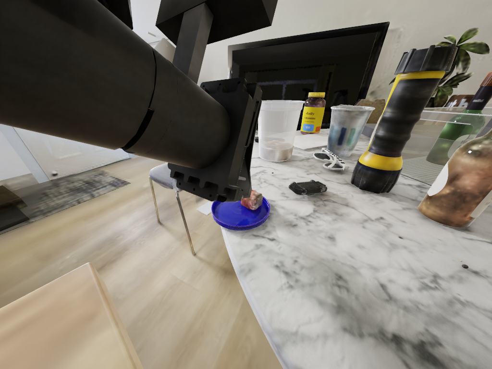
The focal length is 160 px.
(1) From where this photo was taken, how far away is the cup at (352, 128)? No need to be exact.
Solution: 15 inches
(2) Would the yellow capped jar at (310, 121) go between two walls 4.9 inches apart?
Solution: yes
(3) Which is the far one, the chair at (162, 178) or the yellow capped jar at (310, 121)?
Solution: the chair
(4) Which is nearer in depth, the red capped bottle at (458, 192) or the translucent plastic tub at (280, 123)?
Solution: the red capped bottle
